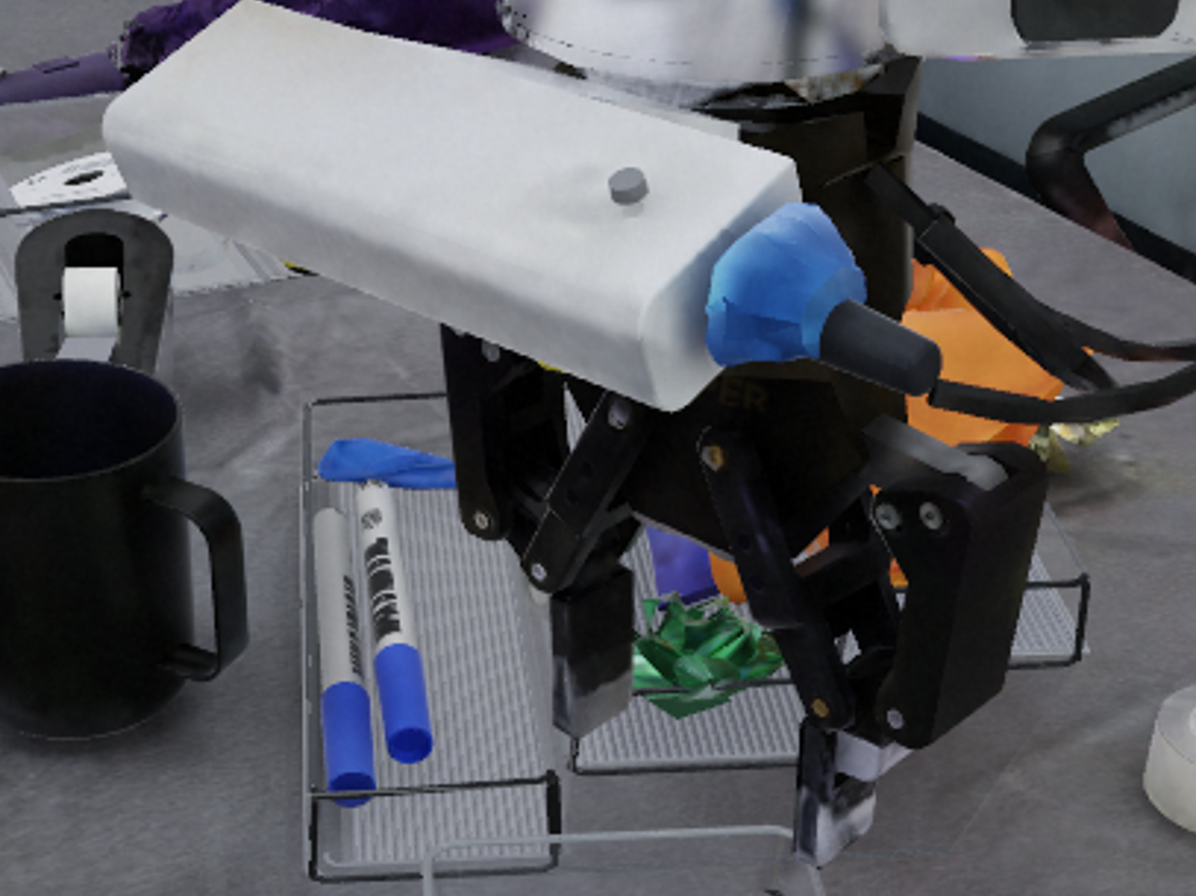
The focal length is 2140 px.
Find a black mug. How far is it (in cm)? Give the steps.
Location: (45, 562)
Opposite edges: (52, 358), (123, 731)
Size in pixels = sqrt((123 - 52)**2 + (731 - 358)**2) = 380 px
Actual size ~ 12.5 cm
Distance = focal length * actual size / size in pixels = 2140 * 12.5 / 380 = 70.4 cm
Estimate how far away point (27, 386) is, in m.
0.705
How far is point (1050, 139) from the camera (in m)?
1.577
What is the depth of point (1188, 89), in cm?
161.0
